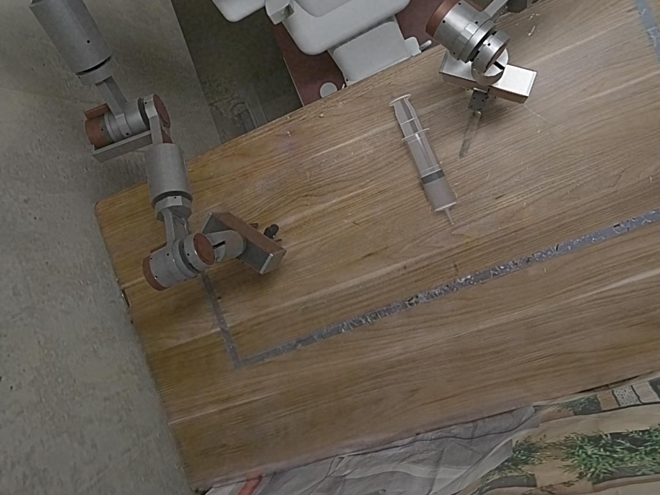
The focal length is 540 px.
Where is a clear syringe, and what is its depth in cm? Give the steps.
Position in the image: (425, 171)
Edges: (397, 98), (449, 207)
Size in the image = √((449 - 397)² + (207 - 98)²) = 121 px
Actual size ≈ 24.4 cm
Depth = focal length · actual size / size in the image = 540 · 24.4 / 121 = 108.9 cm
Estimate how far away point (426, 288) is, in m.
1.132
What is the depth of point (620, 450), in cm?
78.7
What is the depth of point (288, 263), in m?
1.213
